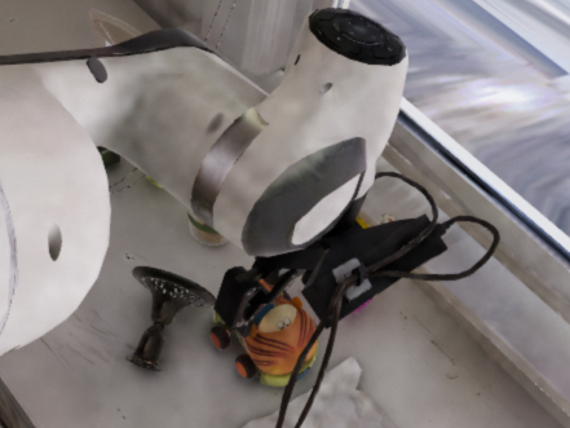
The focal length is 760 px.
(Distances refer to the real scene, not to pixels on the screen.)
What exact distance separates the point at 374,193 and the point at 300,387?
0.804 ft

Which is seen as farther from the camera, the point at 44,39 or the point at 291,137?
the point at 44,39

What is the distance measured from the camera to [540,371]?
0.782 meters

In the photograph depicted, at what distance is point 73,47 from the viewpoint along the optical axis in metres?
1.082

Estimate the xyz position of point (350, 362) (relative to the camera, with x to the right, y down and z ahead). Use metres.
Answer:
(0.070, 0.158, 0.808)

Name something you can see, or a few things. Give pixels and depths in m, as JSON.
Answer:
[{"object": "dark metal candle holder", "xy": [163, 316], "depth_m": 0.785}]

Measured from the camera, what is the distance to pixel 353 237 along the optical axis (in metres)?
0.620

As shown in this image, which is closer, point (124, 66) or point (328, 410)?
point (124, 66)

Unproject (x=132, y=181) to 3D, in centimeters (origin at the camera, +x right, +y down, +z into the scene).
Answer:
(-18.8, -4.0, 94.8)

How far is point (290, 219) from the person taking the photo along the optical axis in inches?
18.74

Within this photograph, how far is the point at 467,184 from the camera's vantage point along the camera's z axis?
85.8cm

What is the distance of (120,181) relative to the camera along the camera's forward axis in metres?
0.904

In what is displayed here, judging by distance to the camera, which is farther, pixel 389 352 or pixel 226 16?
pixel 226 16

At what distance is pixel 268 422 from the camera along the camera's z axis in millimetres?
770

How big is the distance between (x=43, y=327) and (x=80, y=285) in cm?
2.2

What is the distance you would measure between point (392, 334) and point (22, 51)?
2.075 ft

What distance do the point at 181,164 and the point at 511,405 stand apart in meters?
0.529

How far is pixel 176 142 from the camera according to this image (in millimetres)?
487
